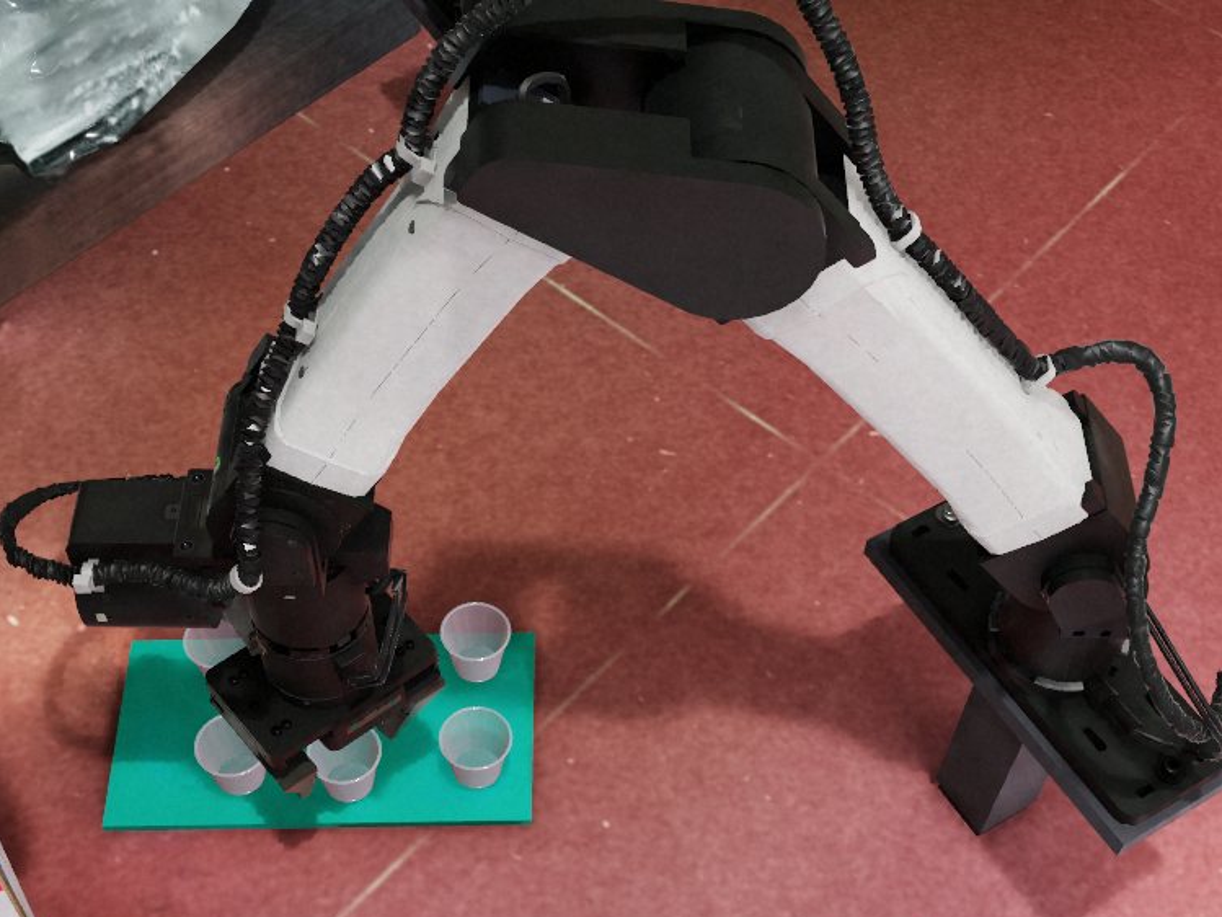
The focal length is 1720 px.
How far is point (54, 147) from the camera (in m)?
1.184
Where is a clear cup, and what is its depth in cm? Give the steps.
Position in the image: (480, 743)
Edge pixels: (475, 706), (475, 788)
Span in pixels = 788 - 706 = 82 px
Real span: about 4.6 cm
Depth = focal length * real span / span in pixels = 1720 * 4.6 / 82 = 96.5 cm
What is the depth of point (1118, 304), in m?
1.248
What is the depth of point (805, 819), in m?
0.994
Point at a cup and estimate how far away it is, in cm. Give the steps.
Position in the image: (460, 630)
Edge pixels: (461, 604), (495, 672)
Span in pixels = sqrt((495 - 461)^2 + (672 - 604)^2) = 76 px
Real span: about 4.5 cm
Depth = focal length * real span / span in pixels = 1720 * 4.5 / 76 = 101.8 cm
